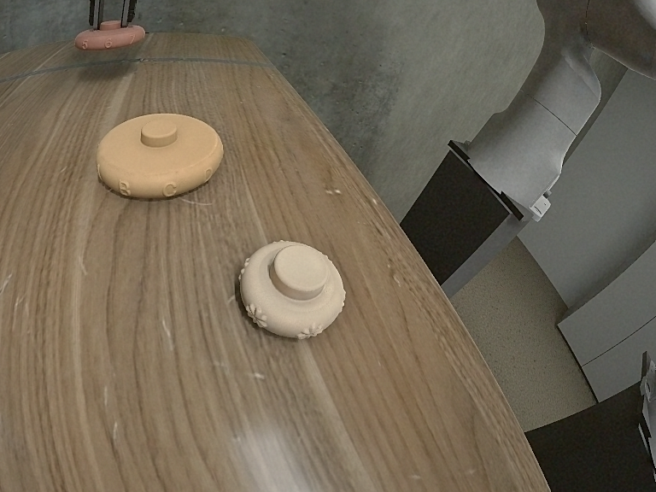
Straight-line distance, the surface at (168, 288) to the surface at (429, 448): 15.0 centimetres.
Relative to the camera, the surface at (476, 58) sits at a depth of 78.2 centimetres.
The distance of the surface at (448, 263) from the surface at (93, 407) is about 47.1 centimetres.
Looking through the camera, the surface at (93, 407) is about 7.8 centimetres away.
Seen from the camera, the surface at (300, 266) lies at a depth of 12.9 centimetres.
Measured from the camera, the surface at (471, 430) is 12.6 centimetres away.
